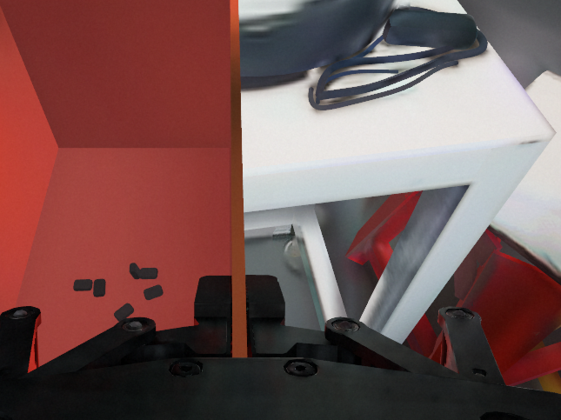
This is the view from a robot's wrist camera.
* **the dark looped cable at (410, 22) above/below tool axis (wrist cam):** 112 mm up
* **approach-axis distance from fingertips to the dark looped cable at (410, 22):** 250 mm
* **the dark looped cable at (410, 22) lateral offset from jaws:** 129 mm right
